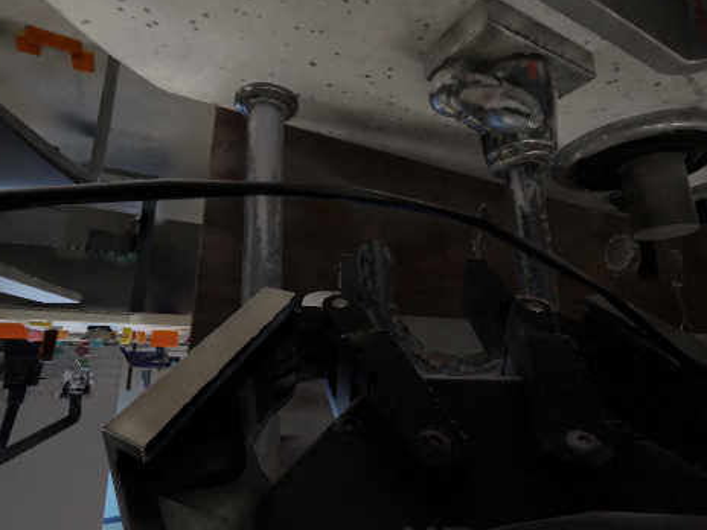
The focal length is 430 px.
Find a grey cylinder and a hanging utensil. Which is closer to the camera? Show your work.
Grey cylinder: pixel (663, 207), depth ≈ 32.9 cm
Hanging utensil: pixel (619, 245), depth ≈ 41.7 cm
Depths: 32.9 < 41.7
Closer to the camera: grey cylinder
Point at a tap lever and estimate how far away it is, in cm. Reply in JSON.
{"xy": [479, 99], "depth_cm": 19.5}
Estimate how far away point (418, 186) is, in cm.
38.7
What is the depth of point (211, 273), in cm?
27.8
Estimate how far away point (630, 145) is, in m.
0.34
